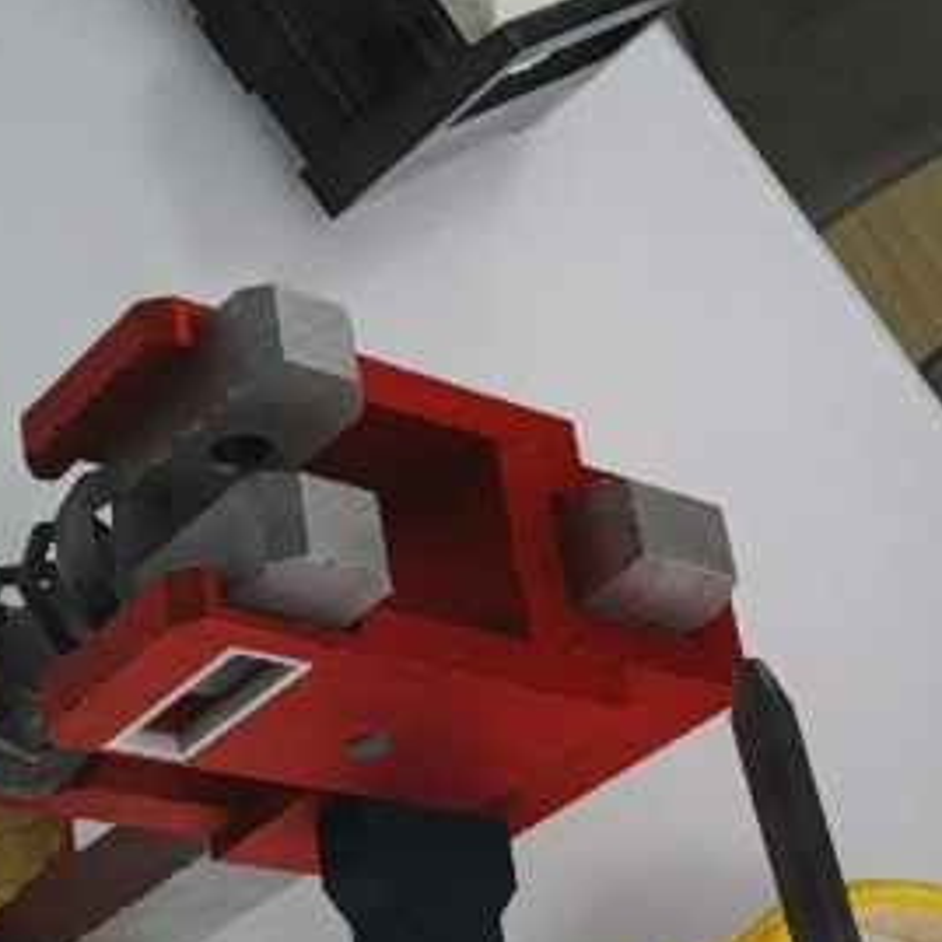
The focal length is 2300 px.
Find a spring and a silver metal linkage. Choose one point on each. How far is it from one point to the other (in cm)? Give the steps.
Spring: pixel (85, 499), depth: about 26.7 cm
Silver metal linkage: pixel (295, 527), depth: about 24.0 cm
Gap in the image plane: about 2.8 cm
Depth gap = 26.7 - 24.0 = 2.7 cm
Straight-line distance = sqrt(gap in the image plane^2 + depth gap^2) = sqrt(2.8^2 + 2.7^2) = 3.9 cm
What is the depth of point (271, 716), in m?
0.262
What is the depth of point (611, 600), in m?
0.282
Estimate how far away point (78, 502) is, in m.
0.266
